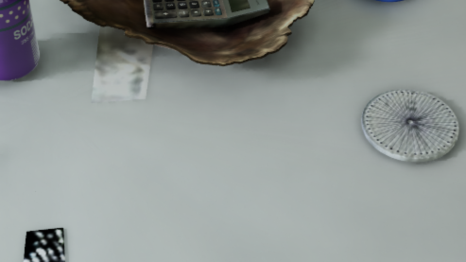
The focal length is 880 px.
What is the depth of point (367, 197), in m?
0.86
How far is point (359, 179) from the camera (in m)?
0.88
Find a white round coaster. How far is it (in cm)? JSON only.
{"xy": [404, 122], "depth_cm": 93.4}
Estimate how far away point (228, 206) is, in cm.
84.7
